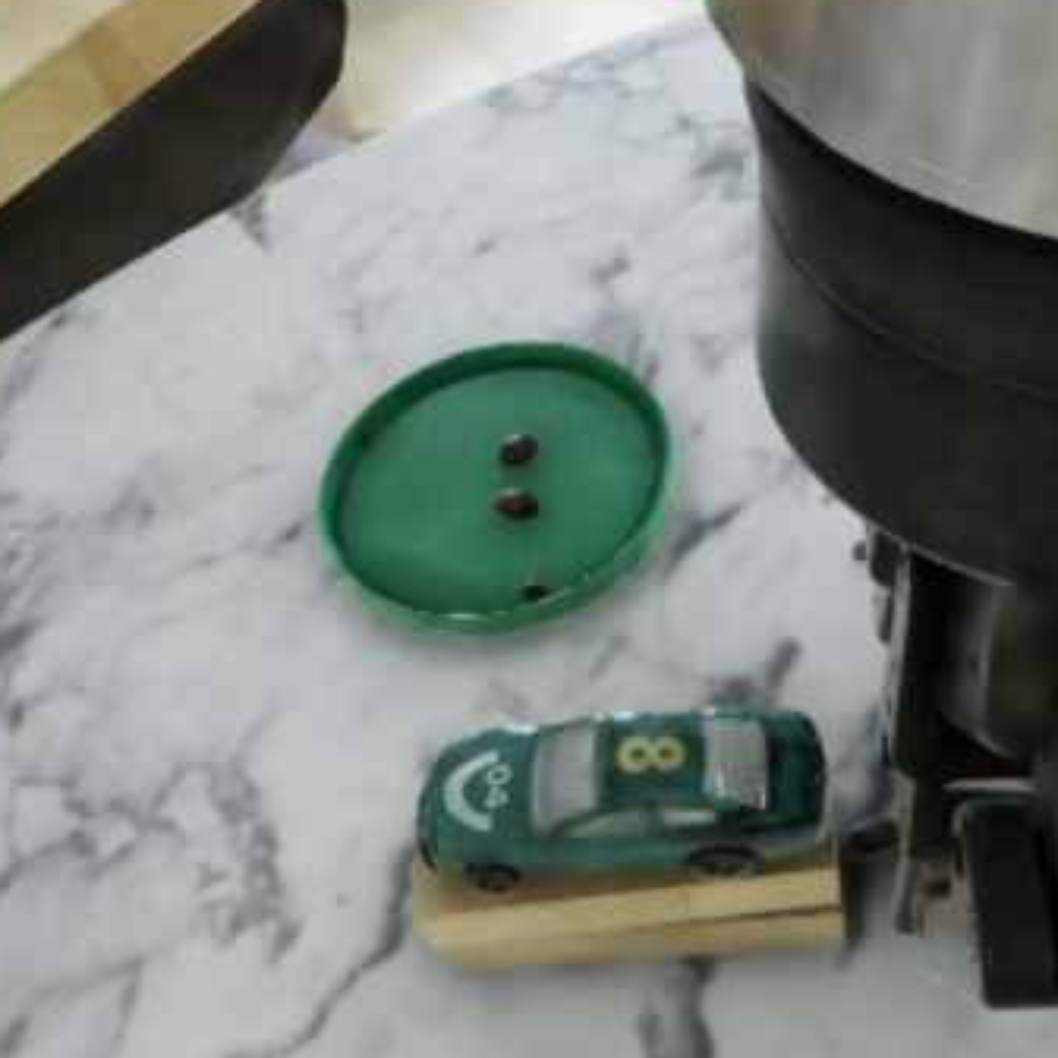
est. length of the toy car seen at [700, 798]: 7 cm
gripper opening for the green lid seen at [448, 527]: 9 cm
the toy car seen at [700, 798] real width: 3 cm
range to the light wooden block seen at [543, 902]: 25 cm
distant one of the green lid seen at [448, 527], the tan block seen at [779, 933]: The green lid
